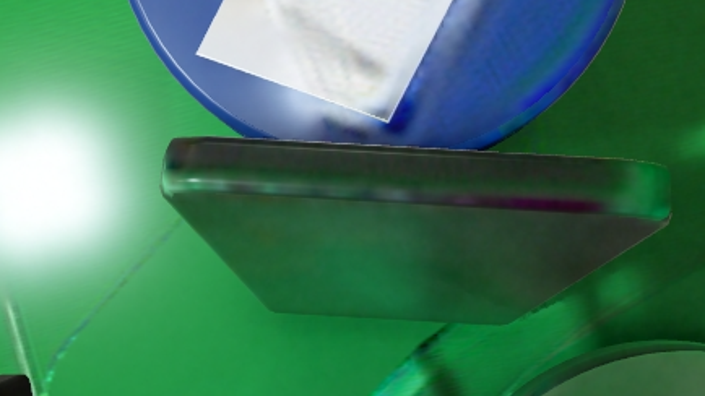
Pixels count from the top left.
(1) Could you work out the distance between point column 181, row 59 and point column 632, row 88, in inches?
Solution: About 7.4 in, straight-line.
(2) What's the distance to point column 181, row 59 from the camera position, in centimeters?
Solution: 14.6 cm or so.
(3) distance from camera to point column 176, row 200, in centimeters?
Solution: 13.7 cm or so.
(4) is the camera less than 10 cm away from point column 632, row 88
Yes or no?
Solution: no
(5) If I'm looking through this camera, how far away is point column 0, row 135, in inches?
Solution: The camera is 11.6 in from point column 0, row 135.
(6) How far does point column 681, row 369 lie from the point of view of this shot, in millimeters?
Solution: It's 247 mm away.
